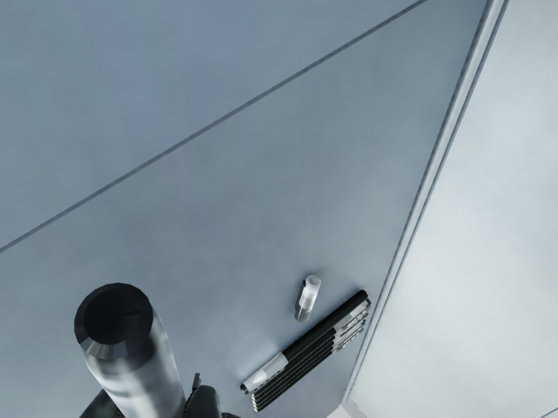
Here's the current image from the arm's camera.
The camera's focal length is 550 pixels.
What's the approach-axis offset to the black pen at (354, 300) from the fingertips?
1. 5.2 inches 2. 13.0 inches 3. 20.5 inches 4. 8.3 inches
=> 2. 13.0 inches
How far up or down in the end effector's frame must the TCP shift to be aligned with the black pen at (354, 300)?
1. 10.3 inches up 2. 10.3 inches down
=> 2. 10.3 inches down
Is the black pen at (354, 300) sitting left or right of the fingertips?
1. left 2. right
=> 2. right
